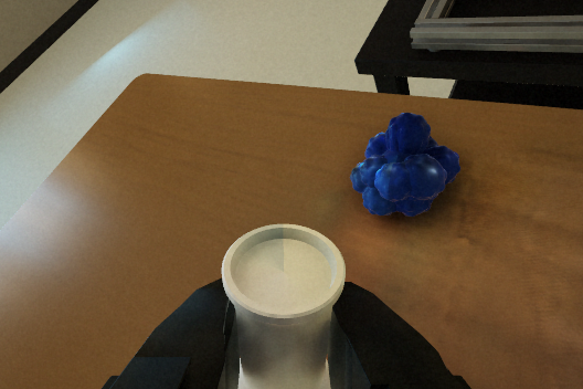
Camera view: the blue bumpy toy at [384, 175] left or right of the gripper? Right.
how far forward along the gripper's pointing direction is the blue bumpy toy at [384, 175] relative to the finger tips Still 51 mm.
